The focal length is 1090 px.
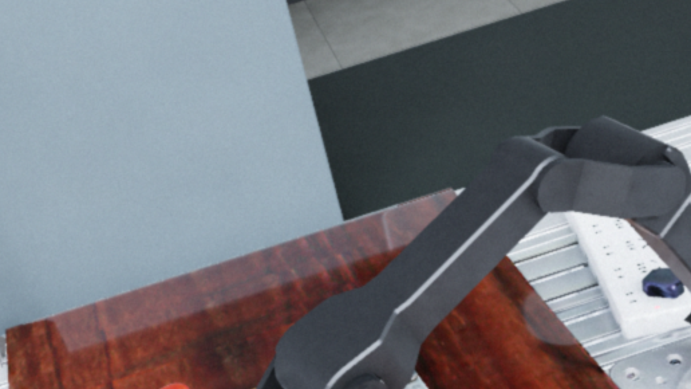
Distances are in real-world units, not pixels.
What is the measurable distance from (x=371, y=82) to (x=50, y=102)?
0.709 meters

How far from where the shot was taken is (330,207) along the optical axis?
1.422 meters

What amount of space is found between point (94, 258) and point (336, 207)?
319mm

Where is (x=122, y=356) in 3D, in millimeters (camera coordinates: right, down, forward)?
(-266, 192, 1288)

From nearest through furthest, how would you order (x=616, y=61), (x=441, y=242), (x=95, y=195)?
(x=441, y=242) < (x=95, y=195) < (x=616, y=61)

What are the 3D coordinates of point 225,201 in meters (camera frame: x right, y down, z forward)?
(-0.153, 0.009, 1.379)

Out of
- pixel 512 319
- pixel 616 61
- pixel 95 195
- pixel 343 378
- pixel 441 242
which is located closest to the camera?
pixel 343 378

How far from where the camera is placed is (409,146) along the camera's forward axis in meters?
1.649

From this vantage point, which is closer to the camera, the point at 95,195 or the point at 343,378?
the point at 343,378

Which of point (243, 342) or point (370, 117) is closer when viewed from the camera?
point (243, 342)

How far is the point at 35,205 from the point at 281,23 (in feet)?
1.226

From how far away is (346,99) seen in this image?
5.937 feet

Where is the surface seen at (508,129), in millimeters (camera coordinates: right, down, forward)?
(243, -97, 1630)

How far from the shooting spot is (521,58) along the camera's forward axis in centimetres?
179.9

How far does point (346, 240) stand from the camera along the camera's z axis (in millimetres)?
1384

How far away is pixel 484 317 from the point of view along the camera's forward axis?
47.66 inches

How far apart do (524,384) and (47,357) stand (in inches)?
22.96

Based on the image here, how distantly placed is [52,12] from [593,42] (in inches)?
37.13

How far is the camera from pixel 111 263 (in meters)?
1.384

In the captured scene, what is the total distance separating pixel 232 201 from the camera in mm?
1381

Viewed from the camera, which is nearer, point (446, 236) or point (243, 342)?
point (446, 236)

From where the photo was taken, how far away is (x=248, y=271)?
1373mm

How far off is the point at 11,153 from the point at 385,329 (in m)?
0.752
